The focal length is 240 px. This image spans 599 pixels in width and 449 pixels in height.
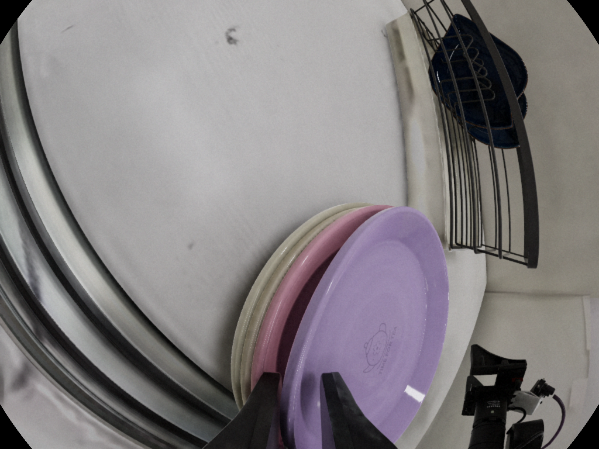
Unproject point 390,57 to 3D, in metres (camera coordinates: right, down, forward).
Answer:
(0.132, -0.243, 0.273)

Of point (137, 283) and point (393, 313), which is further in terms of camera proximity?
point (393, 313)

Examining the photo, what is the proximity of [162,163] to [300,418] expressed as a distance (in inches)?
5.94

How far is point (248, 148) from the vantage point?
14.2 centimetres

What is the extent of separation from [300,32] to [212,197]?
17.4 cm

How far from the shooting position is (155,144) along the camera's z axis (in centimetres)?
10.8

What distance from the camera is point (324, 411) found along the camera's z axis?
0.080 metres

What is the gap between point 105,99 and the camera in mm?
87

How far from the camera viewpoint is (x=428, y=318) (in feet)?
0.653

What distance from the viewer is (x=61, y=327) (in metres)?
0.077

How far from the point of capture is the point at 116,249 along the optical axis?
9.5 cm

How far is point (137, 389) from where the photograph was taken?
0.328 ft

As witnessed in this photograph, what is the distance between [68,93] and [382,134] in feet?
0.884

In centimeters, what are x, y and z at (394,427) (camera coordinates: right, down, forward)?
(8.3, 17.8, 14.6)

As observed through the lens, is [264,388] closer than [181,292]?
Yes

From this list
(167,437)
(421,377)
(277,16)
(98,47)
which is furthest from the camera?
(421,377)

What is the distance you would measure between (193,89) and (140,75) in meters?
0.035
